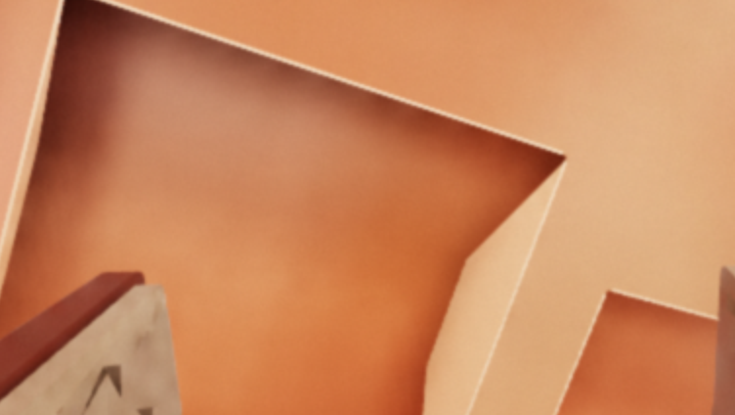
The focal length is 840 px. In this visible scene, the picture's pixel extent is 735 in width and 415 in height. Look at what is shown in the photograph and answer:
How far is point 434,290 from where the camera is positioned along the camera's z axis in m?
0.183

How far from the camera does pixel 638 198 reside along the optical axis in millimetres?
155

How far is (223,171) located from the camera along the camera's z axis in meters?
0.166

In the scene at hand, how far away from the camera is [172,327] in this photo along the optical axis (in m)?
0.172

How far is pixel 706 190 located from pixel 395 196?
0.062 m

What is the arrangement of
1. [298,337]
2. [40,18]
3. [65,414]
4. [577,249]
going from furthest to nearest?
[298,337] → [577,249] → [40,18] → [65,414]

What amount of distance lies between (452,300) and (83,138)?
8.1 centimetres

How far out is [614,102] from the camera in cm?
14.8

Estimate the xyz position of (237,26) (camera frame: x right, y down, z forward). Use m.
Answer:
(-0.020, -0.027, 0.132)

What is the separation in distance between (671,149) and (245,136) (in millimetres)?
81

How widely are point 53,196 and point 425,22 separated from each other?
3.01 inches

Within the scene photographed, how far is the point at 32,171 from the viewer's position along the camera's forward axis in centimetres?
15.9

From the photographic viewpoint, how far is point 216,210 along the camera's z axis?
168mm

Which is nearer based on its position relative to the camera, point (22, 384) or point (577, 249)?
point (22, 384)

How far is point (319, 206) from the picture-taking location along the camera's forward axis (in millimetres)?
172

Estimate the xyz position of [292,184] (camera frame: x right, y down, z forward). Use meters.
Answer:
(-0.015, -0.004, 0.170)

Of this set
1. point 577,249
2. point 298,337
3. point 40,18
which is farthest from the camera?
point 298,337

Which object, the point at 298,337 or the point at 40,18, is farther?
the point at 298,337

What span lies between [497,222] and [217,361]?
2.61 inches

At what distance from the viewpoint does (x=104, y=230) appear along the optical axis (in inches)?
6.48

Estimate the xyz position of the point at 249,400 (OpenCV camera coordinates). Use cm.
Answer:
(-2.5, 4.1, 18.0)

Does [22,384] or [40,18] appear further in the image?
[40,18]

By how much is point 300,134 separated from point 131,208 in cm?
3.5
